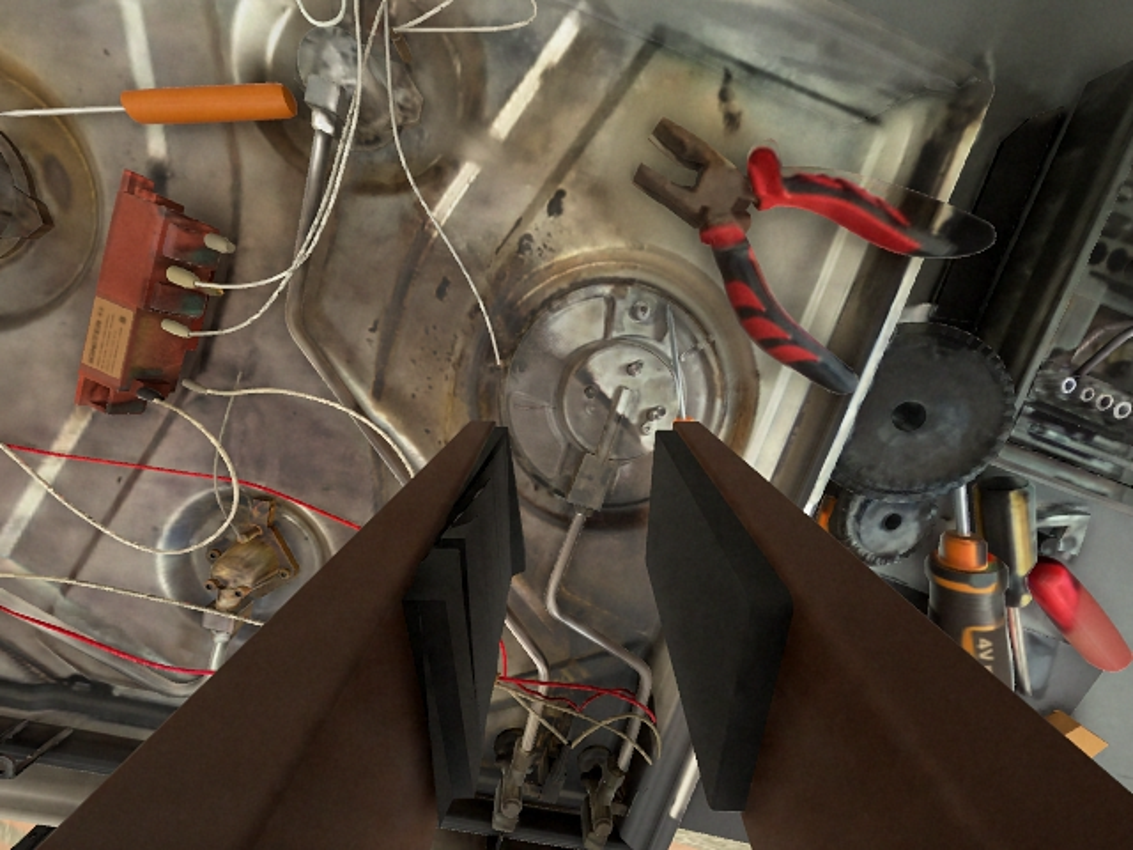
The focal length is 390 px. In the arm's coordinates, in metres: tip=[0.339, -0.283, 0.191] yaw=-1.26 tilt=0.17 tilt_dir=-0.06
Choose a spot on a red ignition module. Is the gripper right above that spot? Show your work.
Red ignition module: at (142, 349)
Spot straight below the gripper: (560, 397)
Offset right in the image: about -0.186 m
Offset up in the image: about 0.026 m
Image right, in the arm's axes = (cos(yaw), sin(yaw)) = (cos(-1.26), sin(-1.26)) = (0.306, -0.952)
Image up, in the arm's axes = (-sin(yaw), cos(yaw)) = (0.952, 0.306)
Move = offset right * image right + offset up * image up = -0.186 * (0.306, -0.952) + 0.026 * (0.952, 0.306) = (-0.032, 0.185) m
Target = tip + move = (0.339, -0.283) + (-0.032, 0.185) = (0.307, -0.098) m
Length of the move = sqrt((-0.032)^2 + 0.185^2) = 0.188 m
Lined up (within 0.02 m)? 0.188 >= 0.02, so no
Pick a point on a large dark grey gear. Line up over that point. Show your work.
Large dark grey gear: at (917, 436)
Spot straight below the gripper: (560, 397)
Offset right in the image: about 0.182 m
Offset up in the image: about -0.019 m
Image right, in the arm's axes = (cos(yaw), sin(yaw)) = (cos(-1.26), sin(-1.26)) = (0.306, -0.952)
Image up, in the arm's axes = (-sin(yaw), cos(yaw)) = (0.952, 0.306)
Move = offset right * image right + offset up * image up = 0.182 * (0.306, -0.952) + (-0.019) * (0.952, 0.306) = (0.038, -0.179) m
Target = tip + move = (0.339, -0.283) + (0.038, -0.179) = (0.377, -0.462) m
Length of the move = sqrt(0.038^2 + (-0.179)^2) = 0.183 m
Lined up to begin with (within 0.02 m)? 0.183 >= 0.02, so no
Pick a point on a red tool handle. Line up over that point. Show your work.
Red tool handle: at (1086, 620)
Spot straight below the gripper: (560, 397)
Offset right in the image: about 0.335 m
Offset up in the image: about -0.145 m
Image right, in the arm's axes = (cos(yaw), sin(yaw)) = (cos(-1.26), sin(-1.26)) = (0.306, -0.952)
Image up, in the arm's axes = (-sin(yaw), cos(yaw)) = (0.952, 0.306)
Move = offset right * image right + offset up * image up = 0.335 * (0.306, -0.952) + (-0.145) * (0.952, 0.306) = (-0.036, -0.363) m
Target = tip + move = (0.339, -0.283) + (-0.036, -0.363) = (0.303, -0.646) m
Length of the move = sqrt((-0.036)^2 + (-0.363)^2) = 0.365 m
Lined up to begin with (within 0.02 m)? 0.365 >= 0.02, so no
